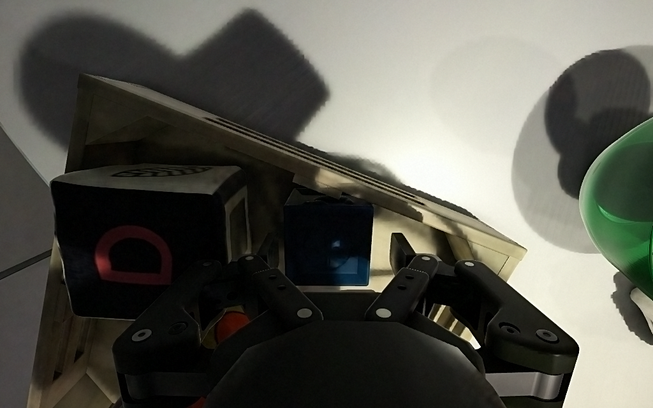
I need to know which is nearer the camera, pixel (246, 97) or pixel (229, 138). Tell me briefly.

Pixel (229, 138), by the look of it.

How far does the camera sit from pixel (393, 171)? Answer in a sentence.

It's roughly 0.225 metres from the lens.

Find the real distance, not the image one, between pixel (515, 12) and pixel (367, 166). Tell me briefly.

Around 0.143 metres, point to point.

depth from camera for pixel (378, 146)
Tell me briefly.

Around 0.220 metres.

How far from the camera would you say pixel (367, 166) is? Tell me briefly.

0.223 metres from the camera.

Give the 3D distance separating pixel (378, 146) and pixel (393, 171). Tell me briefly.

approx 0.023 metres

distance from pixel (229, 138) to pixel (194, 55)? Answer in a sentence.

That's roughly 0.085 metres.

